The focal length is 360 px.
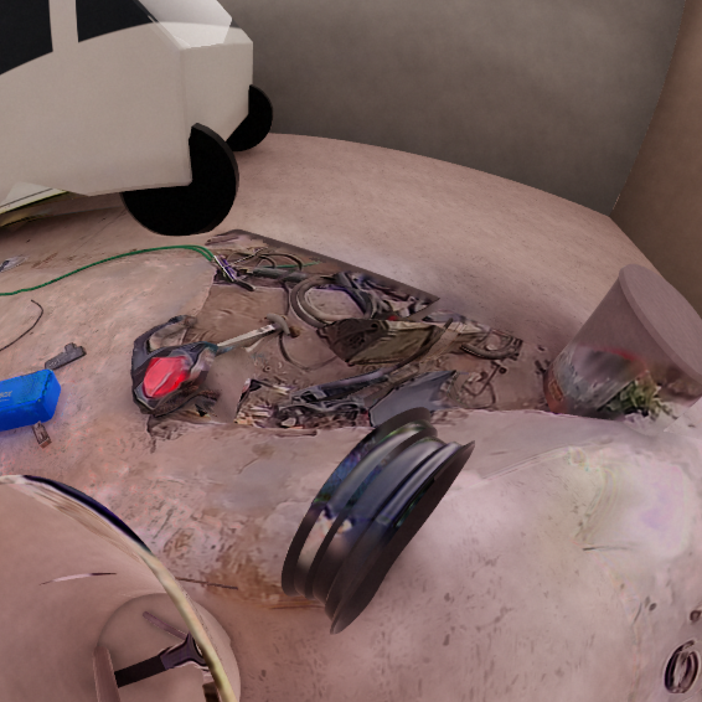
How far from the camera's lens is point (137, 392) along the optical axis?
0.644m

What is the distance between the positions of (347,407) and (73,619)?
2.405ft

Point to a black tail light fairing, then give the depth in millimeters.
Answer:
(165, 381), 676 millimeters

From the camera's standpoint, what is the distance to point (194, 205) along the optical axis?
1267 mm

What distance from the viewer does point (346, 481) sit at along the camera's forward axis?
0.266 metres

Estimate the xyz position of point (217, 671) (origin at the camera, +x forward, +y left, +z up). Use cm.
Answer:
(10.3, 5.7, -14.1)

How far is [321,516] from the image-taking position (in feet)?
0.849

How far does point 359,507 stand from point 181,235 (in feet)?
4.810

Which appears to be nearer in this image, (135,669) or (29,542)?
(29,542)

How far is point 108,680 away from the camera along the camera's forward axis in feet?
0.652

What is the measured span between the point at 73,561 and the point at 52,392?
1.753 ft

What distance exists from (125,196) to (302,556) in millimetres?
1517

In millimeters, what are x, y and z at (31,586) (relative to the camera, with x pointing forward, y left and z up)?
(194, 317, -237)

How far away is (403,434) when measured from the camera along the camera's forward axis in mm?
307

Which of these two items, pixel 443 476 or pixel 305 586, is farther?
pixel 443 476

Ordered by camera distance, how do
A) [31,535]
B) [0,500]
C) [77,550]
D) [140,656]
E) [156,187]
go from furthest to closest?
[156,187]
[140,656]
[77,550]
[31,535]
[0,500]

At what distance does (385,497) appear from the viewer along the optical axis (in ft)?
0.869

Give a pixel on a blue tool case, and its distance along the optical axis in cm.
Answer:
(40,387), 54.7 cm

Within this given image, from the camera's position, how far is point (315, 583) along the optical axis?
0.904 ft
